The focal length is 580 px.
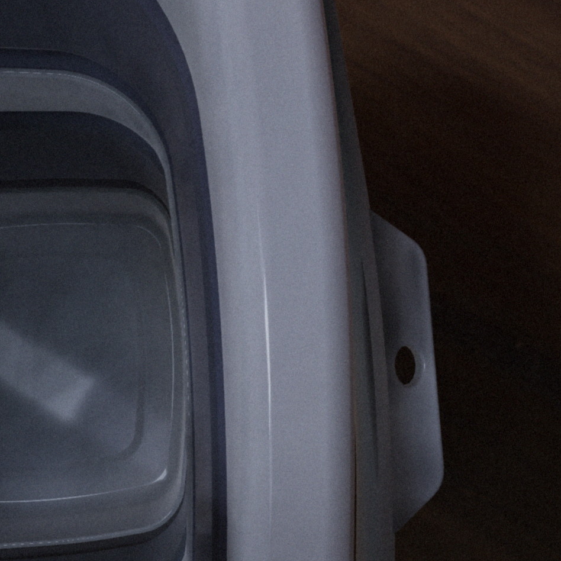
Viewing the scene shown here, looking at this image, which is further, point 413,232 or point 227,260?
point 413,232

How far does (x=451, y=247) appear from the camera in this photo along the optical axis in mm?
295

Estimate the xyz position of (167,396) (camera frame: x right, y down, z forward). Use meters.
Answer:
(-0.051, 0.052, 0.262)

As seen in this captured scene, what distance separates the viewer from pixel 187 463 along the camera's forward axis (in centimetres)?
15.7

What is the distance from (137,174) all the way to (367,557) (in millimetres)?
176

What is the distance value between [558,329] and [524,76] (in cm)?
13.0

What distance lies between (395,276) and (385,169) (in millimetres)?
223

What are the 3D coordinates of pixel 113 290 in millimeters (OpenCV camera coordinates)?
(-76, 4, 266)

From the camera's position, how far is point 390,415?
3.29 inches

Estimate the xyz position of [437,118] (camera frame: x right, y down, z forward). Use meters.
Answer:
(0.080, -0.083, 0.301)

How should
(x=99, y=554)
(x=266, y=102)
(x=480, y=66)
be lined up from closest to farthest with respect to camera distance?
(x=266, y=102), (x=99, y=554), (x=480, y=66)

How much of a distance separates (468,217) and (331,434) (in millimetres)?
253

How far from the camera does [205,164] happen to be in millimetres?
112

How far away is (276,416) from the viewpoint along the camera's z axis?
65 mm

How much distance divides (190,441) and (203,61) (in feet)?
0.337

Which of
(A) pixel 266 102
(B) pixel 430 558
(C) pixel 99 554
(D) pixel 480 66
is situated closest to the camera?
(A) pixel 266 102

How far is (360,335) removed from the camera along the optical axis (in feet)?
0.286

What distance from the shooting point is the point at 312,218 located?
0.220 feet

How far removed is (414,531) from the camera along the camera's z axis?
0.282 metres

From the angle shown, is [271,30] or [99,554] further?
[99,554]

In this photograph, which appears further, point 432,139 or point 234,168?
point 432,139

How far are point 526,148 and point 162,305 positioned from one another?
19.8cm

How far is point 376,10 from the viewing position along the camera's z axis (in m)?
0.307
